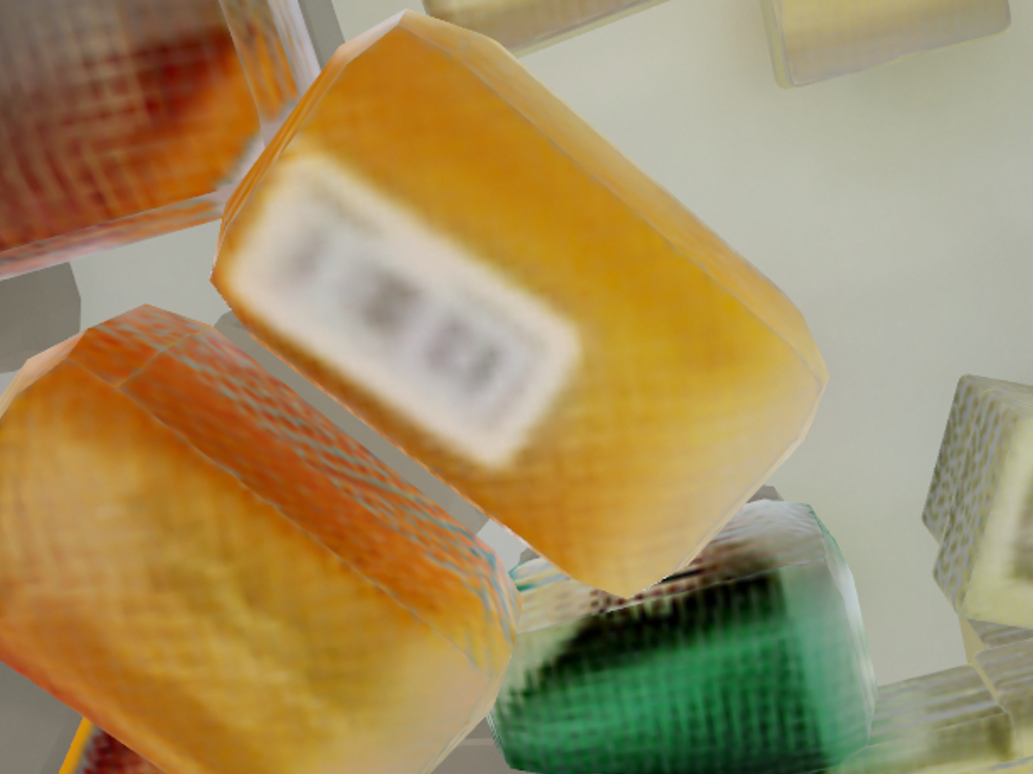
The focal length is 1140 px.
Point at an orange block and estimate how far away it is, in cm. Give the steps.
Position in the image: (227, 554)
Endpoints: (104, 731), (342, 429)
Span in the image = √((342 - 104)² + (731 - 429)²) = 385 px
Real span ≈ 2.5 cm
Distance = focal length · real span / span in the image = 1140 · 2.5 / 385 = 7.4 cm
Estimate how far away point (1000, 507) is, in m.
0.105
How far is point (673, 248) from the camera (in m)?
0.068
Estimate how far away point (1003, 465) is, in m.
0.104
